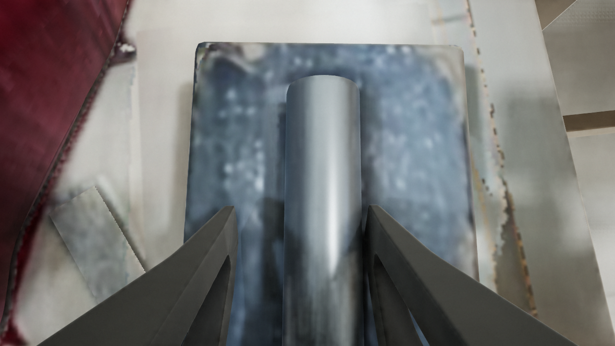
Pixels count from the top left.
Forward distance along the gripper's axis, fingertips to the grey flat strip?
The grey flat strip is 27 mm ahead.
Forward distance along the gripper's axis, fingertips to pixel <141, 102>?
Pixel <141, 102> is 79 mm ahead.
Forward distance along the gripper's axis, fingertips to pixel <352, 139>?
Pixel <352, 139> is 7 mm ahead.
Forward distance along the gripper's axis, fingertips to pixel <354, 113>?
Pixel <354, 113> is 13 mm ahead.
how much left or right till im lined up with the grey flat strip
It comes to 82 mm left.
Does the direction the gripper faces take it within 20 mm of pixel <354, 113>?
No.
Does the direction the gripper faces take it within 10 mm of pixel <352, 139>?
No.
